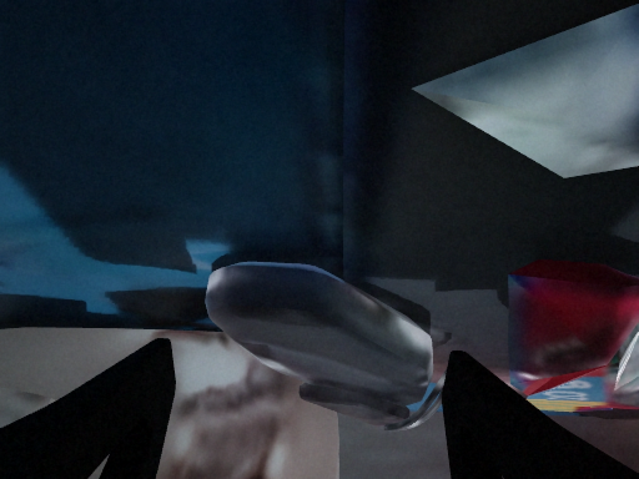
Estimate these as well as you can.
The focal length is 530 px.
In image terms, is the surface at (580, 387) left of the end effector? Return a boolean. False
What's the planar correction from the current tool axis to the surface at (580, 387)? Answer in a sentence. The sideways and vertical offset from the gripper's axis to the surface at (580, 387) is 72 millimeters to the right and 24 millimeters down.
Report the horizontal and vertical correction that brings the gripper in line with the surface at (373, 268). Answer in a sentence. 14 millimeters to the right and 14 millimeters up should do it.
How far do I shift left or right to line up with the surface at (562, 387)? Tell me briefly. Just about 68 millimeters to the right.
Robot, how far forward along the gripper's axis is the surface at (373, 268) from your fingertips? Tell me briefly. Close to 18 millimeters.
